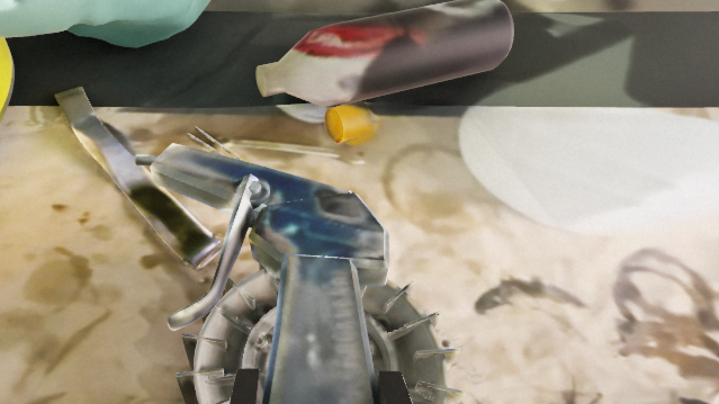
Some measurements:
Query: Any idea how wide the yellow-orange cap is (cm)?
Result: around 3.8 centimetres
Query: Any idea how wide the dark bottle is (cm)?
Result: around 6.1 centimetres
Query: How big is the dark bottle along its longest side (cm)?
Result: around 22.6 centimetres
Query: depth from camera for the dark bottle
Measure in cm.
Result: around 41.9 centimetres
